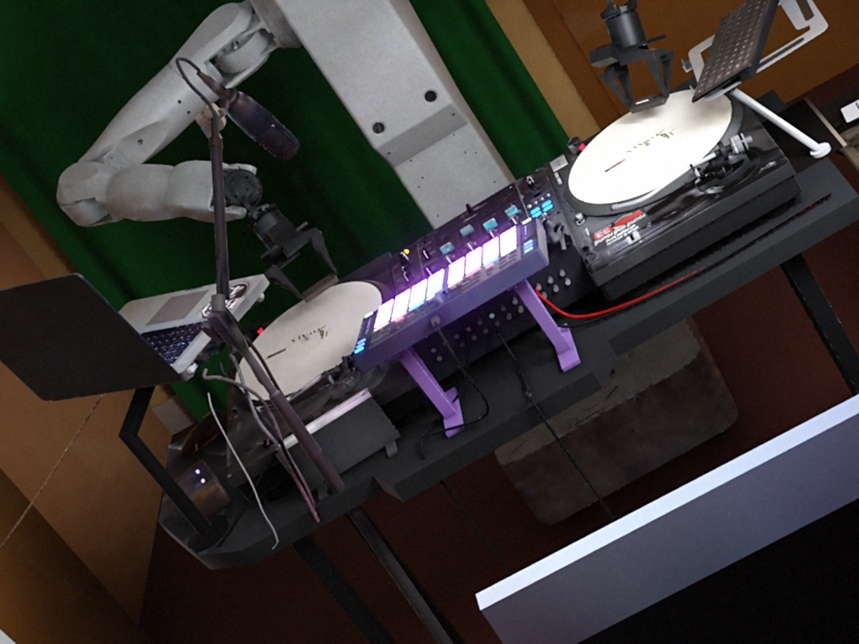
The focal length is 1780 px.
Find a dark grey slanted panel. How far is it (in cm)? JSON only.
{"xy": [366, 428], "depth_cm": 286.0}
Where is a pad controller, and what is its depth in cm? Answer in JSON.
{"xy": [413, 321], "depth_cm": 267.7}
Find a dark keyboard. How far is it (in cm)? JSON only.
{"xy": [744, 45], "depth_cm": 281.9}
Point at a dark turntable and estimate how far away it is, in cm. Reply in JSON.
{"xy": [747, 180], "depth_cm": 274.4}
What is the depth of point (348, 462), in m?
2.88
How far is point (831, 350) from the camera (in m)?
3.26
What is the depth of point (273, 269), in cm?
308.8
